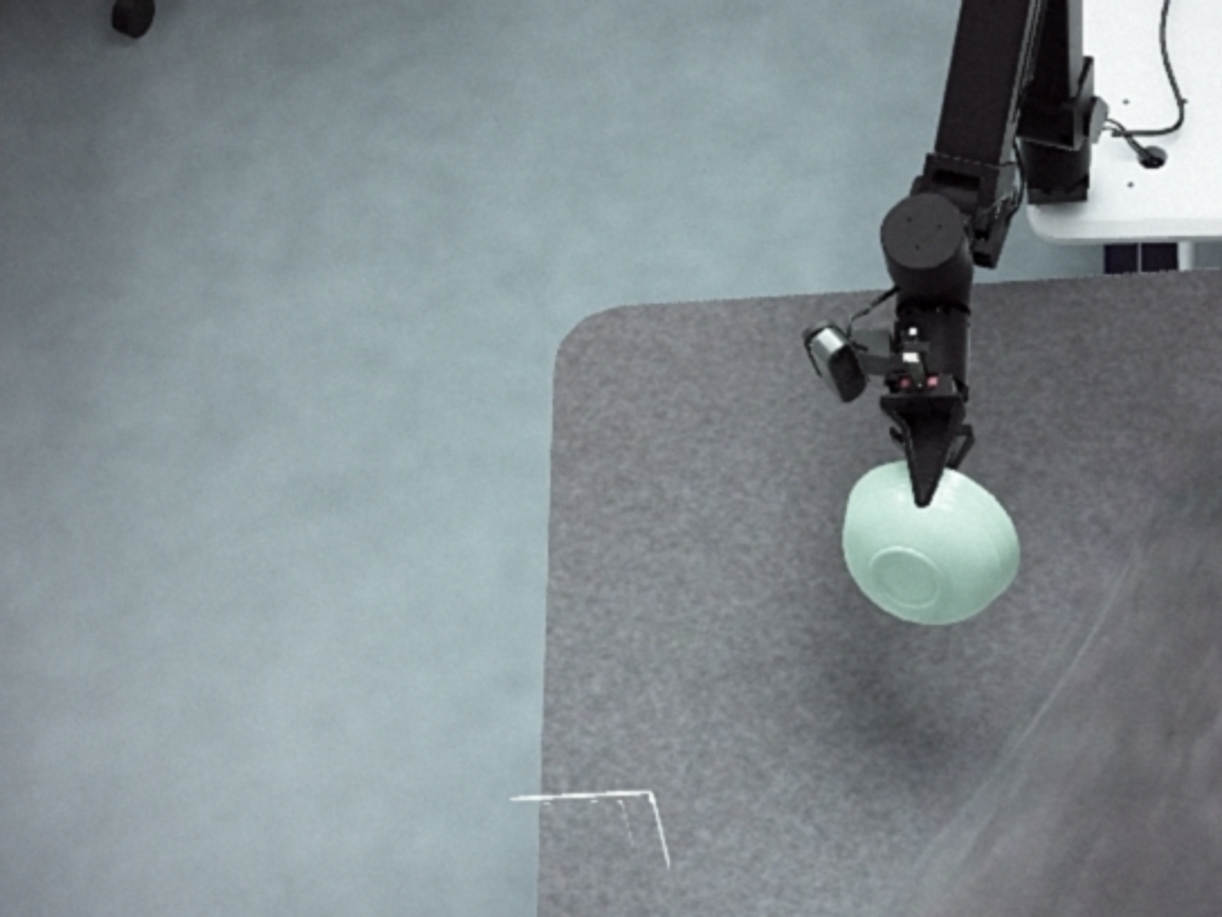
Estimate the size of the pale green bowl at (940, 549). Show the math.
Physical span ≈ 13.2 cm
Opposite edges: (862, 478), (988, 604)
Span in pixels = √((988 − 862)² + (604 − 478)²) = 178 px
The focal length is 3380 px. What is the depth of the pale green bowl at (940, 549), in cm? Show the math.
Distance = focal length × physical span ÷ span in pixels = 3380 × 13.2 ÷ 178 = 250.7 cm
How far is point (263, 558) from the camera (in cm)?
369.6
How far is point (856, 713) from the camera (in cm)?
262.9
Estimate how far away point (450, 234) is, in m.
3.92
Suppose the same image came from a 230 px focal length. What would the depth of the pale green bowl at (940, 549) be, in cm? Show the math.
Distance = focal length × physical span ÷ span in pixels = 230 × 13.2 ÷ 178 = 17.1 cm
